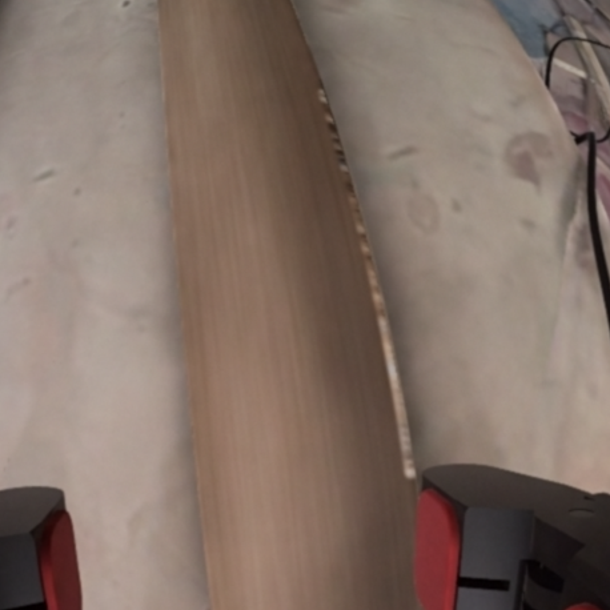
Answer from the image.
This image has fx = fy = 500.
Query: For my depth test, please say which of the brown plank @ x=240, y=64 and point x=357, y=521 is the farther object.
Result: Of the brown plank @ x=240, y=64 and point x=357, y=521, the one with the larger depth is the brown plank @ x=240, y=64.
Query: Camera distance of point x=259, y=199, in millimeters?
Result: The camera is separated from point x=259, y=199 by 251 mm.
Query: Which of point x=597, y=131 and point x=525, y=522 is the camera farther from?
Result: Measured from the camera, the farther of point x=597, y=131 and point x=525, y=522 is point x=597, y=131.
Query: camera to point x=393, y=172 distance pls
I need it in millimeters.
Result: Point x=393, y=172 lies at roughly 297 mm from the camera.
